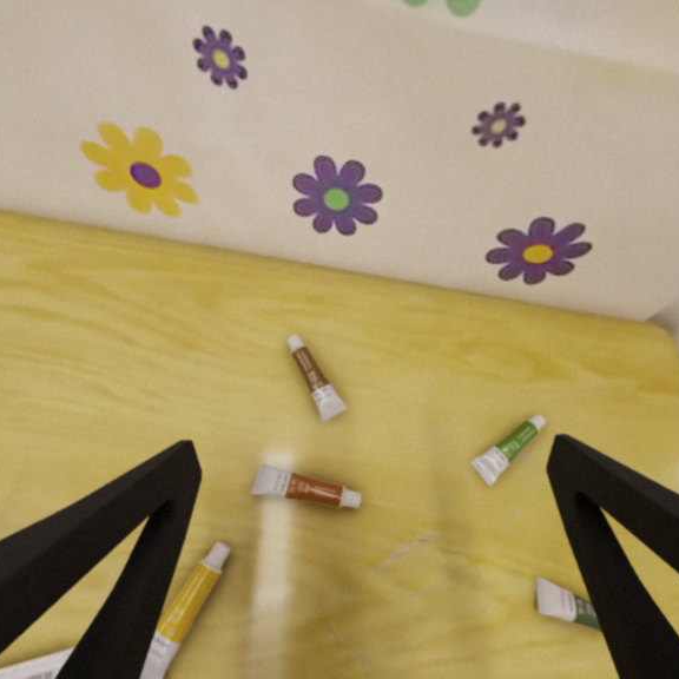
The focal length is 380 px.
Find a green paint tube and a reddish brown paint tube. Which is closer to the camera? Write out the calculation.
Green paint tube: pixel (492, 472), depth ≈ 25.5 cm
Reddish brown paint tube: pixel (295, 489), depth ≈ 22.4 cm
Compare the depths: 22.4 < 25.5
Closer: reddish brown paint tube
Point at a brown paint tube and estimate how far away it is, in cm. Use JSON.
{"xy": [321, 382], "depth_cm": 25.8}
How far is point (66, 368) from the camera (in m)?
0.245
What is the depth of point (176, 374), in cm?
25.5
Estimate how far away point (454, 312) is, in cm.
31.9
